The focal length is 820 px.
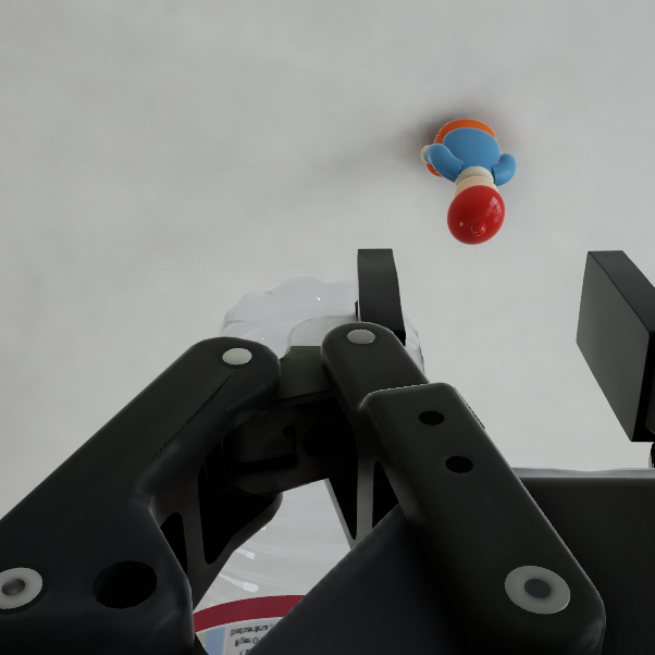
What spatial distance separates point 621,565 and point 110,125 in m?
0.160

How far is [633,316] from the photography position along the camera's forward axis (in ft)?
0.451

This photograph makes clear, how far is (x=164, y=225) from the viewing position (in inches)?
8.77

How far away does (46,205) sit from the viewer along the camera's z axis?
218 mm

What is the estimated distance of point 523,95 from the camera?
190mm

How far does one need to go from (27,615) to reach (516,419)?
8.92 inches

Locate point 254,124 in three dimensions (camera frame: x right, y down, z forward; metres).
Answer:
(-0.018, -0.049, 0.198)

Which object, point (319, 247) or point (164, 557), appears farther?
point (319, 247)

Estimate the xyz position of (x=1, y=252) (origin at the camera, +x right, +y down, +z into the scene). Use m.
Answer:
(-0.091, -0.021, 0.232)

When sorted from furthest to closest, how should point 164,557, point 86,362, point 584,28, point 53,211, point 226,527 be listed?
point 86,362
point 53,211
point 584,28
point 226,527
point 164,557

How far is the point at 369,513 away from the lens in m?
0.105

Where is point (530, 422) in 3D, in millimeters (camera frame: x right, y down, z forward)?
(70, 33, 284)

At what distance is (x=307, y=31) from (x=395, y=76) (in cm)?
2.3

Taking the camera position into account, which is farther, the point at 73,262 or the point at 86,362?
the point at 86,362

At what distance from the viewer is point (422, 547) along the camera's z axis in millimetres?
83

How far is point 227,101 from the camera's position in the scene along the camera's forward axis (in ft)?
0.636

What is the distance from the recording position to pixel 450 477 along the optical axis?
0.086 meters

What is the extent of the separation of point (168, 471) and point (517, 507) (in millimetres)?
40

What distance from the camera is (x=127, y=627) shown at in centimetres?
7.5

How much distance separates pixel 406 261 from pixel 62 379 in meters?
0.122

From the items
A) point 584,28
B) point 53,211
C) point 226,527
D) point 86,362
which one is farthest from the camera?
point 86,362

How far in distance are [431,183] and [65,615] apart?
0.156m

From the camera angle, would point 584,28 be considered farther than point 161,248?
No
